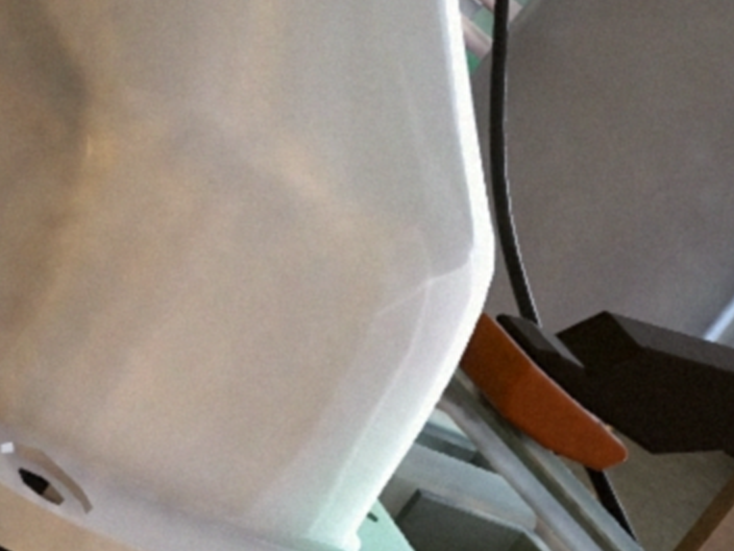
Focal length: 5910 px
more remote of the point at (664, 159) and the point at (126, 230): The point at (664, 159).
shallower of the point at (574, 487) and the point at (432, 165): The point at (432, 165).
d(the point at (126, 230), the point at (574, 487)): 12.0 inches.
the point at (38, 368) depth estimate: 34.9 inches.
the point at (17, 426) distance from lens: 35.0 inches.
